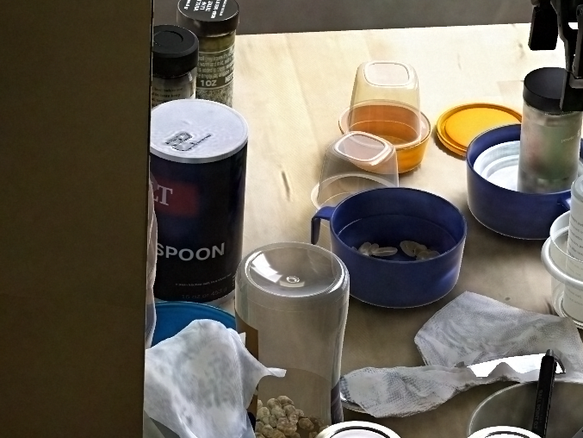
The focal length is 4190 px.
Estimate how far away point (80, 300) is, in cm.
222.1
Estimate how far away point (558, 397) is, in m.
3.083
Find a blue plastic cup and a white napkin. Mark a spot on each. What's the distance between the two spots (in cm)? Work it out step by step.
Blue plastic cup: at (412, 282), depth ≈ 321.5 cm
White napkin: at (378, 391), depth ≈ 309.8 cm
Offset in the image plane ≈ 7.9 cm
Depth offset = 321.5 - 309.8 = 11.7 cm
Straight-line distance = sqrt(offset in the image plane^2 + depth offset^2) = sqrt(7.9^2 + 11.7^2) = 14.1 cm
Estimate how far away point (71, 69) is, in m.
2.143
